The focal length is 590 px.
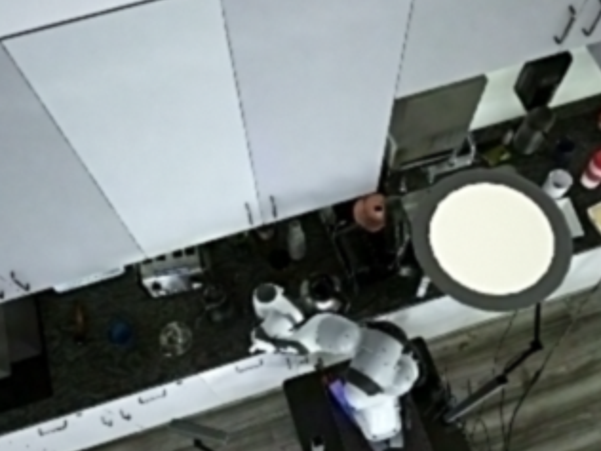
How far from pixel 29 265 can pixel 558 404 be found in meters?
2.582

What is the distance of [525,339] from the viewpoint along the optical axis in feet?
10.307

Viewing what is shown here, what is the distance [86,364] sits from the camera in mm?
2250

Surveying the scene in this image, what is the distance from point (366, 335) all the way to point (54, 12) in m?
1.069

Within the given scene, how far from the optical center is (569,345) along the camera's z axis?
10.243 feet

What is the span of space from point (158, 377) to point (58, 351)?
1.372 ft

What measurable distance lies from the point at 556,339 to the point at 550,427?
46.4 centimetres

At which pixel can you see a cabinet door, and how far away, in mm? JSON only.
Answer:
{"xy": [328, 101], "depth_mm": 1508}

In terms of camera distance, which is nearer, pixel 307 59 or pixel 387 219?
pixel 307 59

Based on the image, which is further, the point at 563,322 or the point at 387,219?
the point at 563,322

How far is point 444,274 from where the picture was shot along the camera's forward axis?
710 millimetres

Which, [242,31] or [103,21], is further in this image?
[242,31]

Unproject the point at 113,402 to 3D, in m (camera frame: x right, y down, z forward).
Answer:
(-0.730, 0.690, 2.270)

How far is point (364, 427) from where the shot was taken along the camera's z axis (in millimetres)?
2162

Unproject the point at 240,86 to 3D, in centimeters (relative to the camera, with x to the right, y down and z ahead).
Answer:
(-13.5, -31.1, 135.7)

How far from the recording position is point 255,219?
193.5 cm

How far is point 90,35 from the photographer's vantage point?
1109mm

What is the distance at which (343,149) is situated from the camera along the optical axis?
5.663 ft
